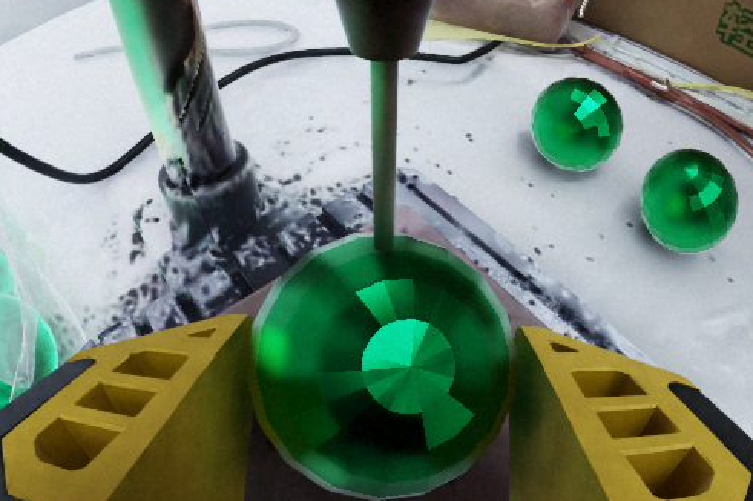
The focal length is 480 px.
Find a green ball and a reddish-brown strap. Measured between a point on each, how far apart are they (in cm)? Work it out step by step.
Green ball: at (350, 360), depth ≈ 6.5 cm
Reddish-brown strap: at (712, 120), depth ≈ 28.8 cm
Difference across the image ≈ 26.9 cm
Depth difference = 28.8 - 6.5 = 22.3 cm
Distance = √(difference across the image² + depth difference²) = √(26.9² + 22.3²) = 34.9 cm
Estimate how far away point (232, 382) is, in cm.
8.2
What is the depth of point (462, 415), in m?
0.067
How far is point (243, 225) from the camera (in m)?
0.190
